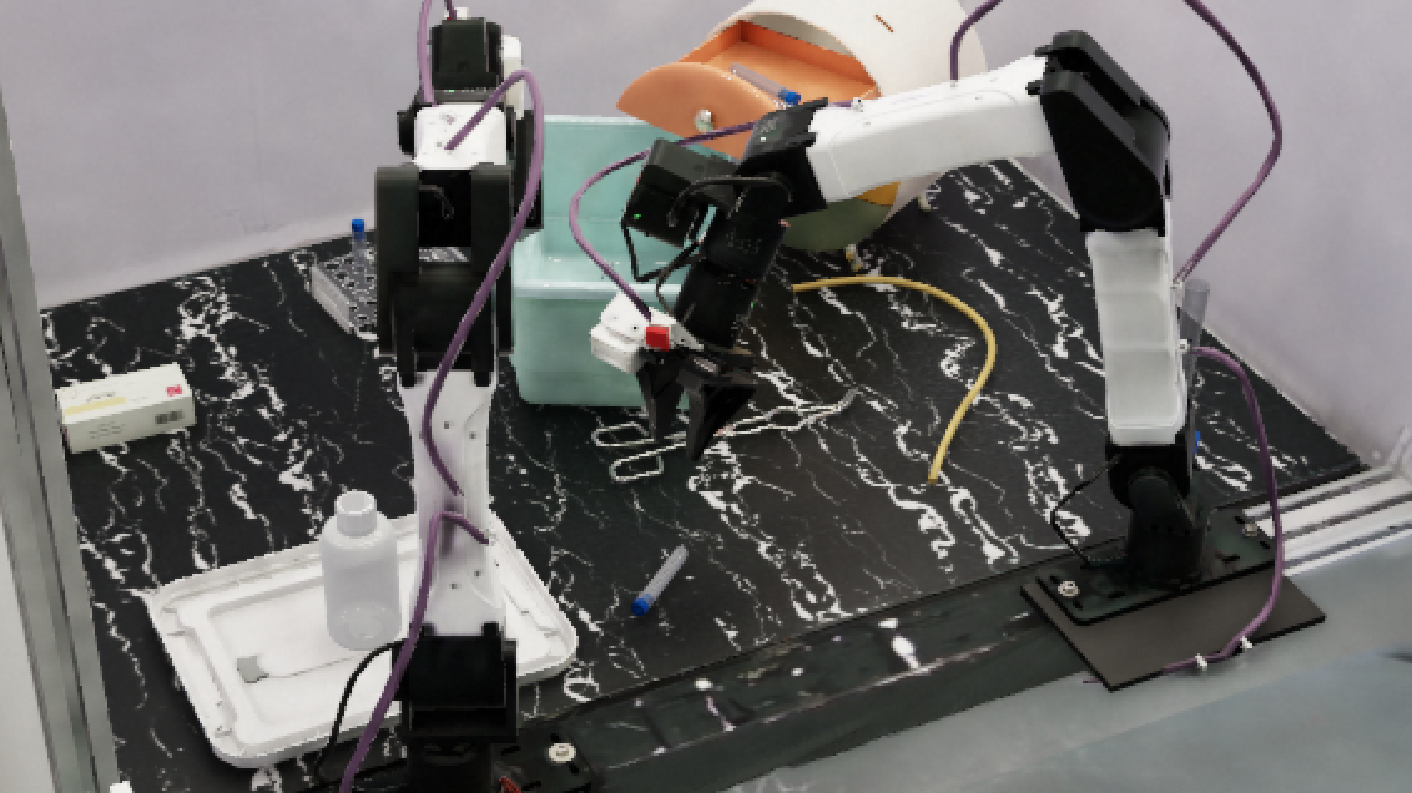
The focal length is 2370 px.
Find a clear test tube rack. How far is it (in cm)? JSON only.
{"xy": [323, 293], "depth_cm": 222.3}
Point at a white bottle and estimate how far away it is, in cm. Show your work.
Position in the image: (377, 617)
Endpoints: (322, 574), (399, 567)
Apparent size = √((399 - 322)² + (574 - 567)²) = 77 px
Physical size ≈ 5.9 cm
Depth = focal length × physical size / apparent size = 2370 × 5.9 / 77 = 181.6 cm
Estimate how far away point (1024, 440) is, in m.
2.079
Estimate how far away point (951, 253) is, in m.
2.314
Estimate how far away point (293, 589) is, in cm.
190.9
